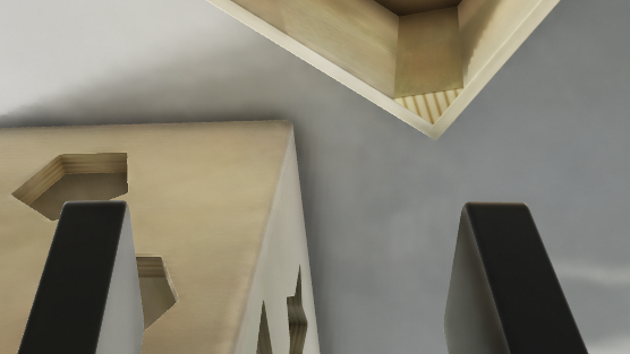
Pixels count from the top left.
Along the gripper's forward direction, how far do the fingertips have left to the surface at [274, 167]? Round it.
Approximately 16 cm.
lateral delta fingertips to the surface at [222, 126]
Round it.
Left by 2 cm.
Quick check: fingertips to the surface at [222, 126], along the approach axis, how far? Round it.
Approximately 19 cm.
